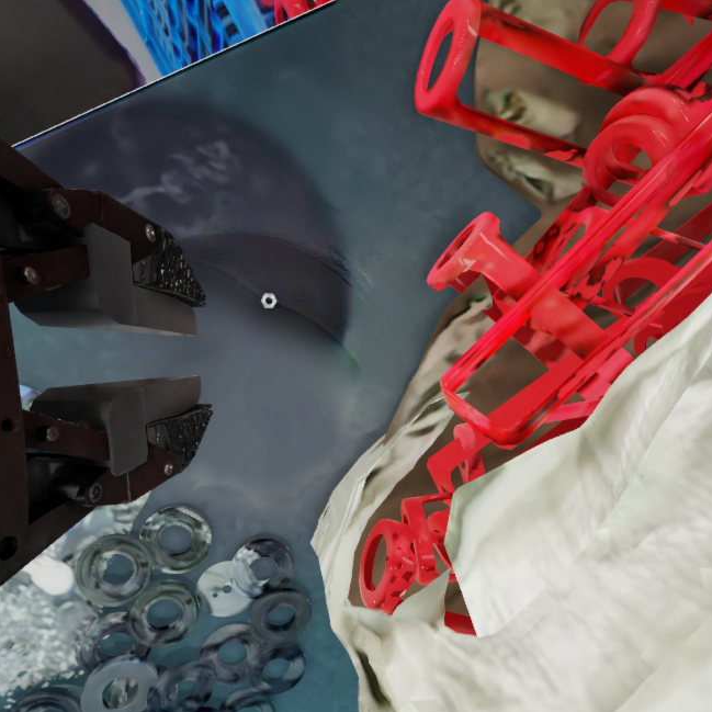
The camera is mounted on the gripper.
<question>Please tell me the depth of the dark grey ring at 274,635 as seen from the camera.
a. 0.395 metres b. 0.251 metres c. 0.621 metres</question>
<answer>b. 0.251 metres</answer>
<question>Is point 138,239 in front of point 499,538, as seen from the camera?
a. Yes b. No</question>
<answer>a. Yes</answer>
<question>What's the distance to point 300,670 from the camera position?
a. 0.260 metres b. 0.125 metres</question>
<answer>a. 0.260 metres</answer>
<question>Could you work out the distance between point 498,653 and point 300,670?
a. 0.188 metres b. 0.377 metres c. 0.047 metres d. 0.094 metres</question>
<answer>a. 0.188 metres</answer>
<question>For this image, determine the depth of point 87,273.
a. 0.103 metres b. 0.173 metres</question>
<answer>a. 0.103 metres</answer>
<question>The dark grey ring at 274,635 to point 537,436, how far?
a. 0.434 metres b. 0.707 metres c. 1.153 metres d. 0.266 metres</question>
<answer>d. 0.266 metres</answer>
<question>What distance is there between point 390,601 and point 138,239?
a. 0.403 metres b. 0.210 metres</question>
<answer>b. 0.210 metres</answer>
